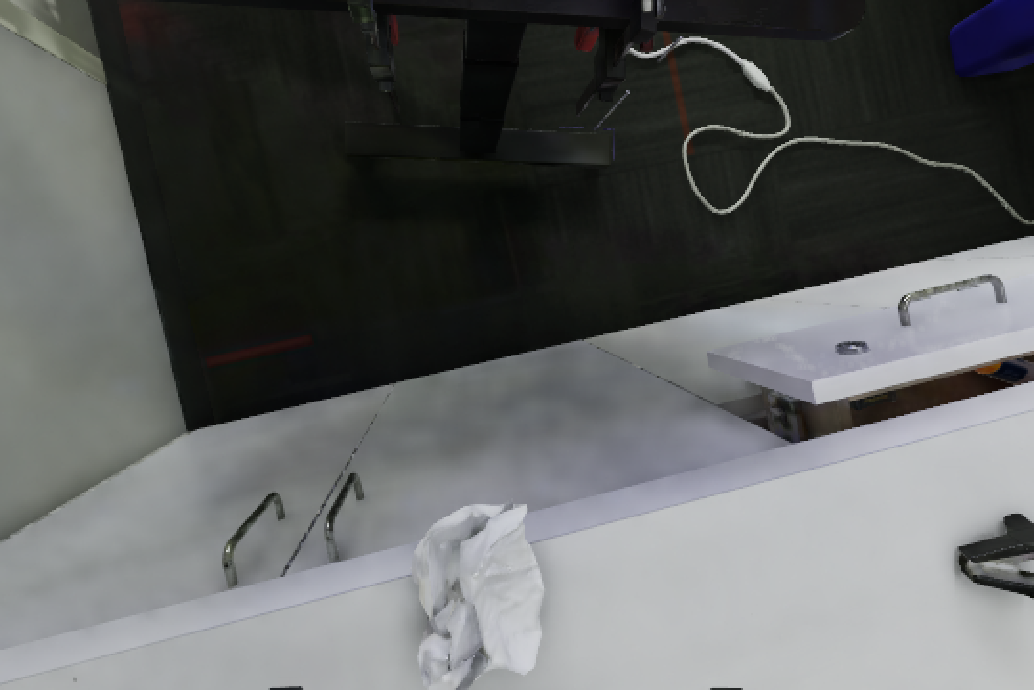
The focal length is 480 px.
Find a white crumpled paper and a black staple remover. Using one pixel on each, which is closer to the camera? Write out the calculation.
White crumpled paper: at (502, 625), depth ≈ 25.9 cm
Black staple remover: at (1008, 549), depth ≈ 30.2 cm
Comparison: 25.9 < 30.2
Closer: white crumpled paper
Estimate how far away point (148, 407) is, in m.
0.91
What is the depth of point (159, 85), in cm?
109.8
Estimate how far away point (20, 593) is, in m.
0.43
